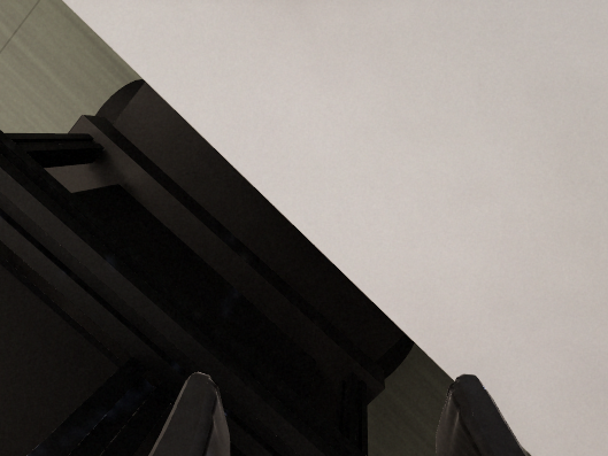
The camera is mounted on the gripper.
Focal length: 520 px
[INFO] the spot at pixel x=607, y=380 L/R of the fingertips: right
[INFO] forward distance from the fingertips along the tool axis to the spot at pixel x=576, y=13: 0.14 meters
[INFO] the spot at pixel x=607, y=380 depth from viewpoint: 0.21 meters
